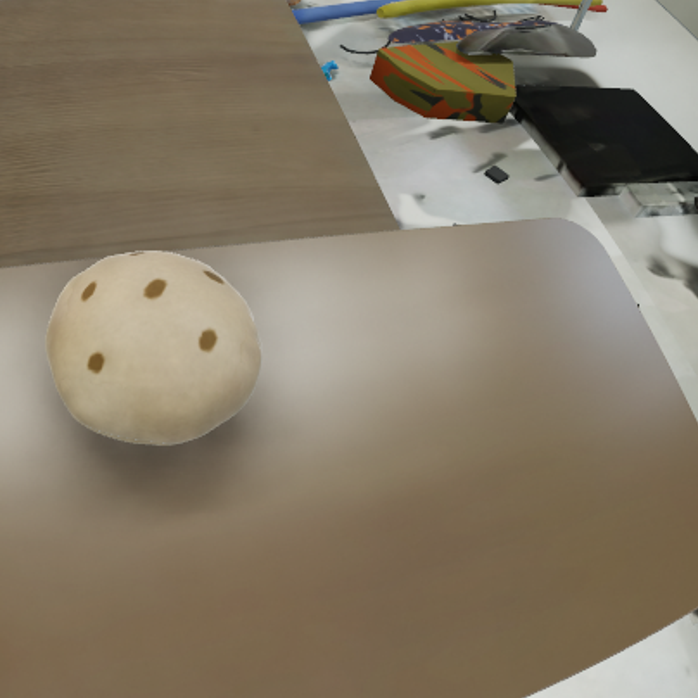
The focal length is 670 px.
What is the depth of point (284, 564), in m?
0.148
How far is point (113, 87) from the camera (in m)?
0.443
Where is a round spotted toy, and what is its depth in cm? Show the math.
Location: (116, 351)
Edge pixels: (53, 380), (252, 314)
Apparent size = √((252 − 53)² + (380 − 314)²) = 210 px
True size ≈ 4.7 cm
Depth = focal length × true size / apparent size = 670 × 4.7 / 210 = 15.0 cm
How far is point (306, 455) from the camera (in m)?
0.166
